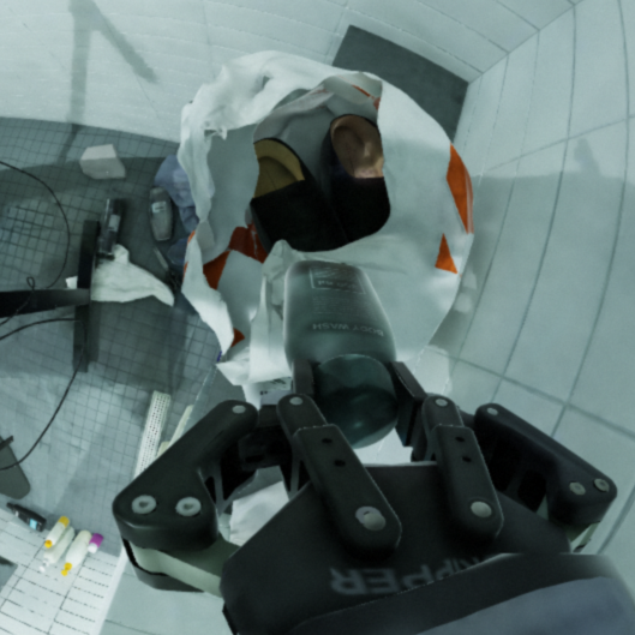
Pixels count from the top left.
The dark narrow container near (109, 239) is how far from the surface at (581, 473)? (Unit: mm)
1463 millimetres

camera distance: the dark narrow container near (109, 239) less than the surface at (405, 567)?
No

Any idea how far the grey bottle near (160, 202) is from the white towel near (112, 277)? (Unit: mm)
337 millimetres

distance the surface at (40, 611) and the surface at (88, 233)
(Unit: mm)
1509 millimetres

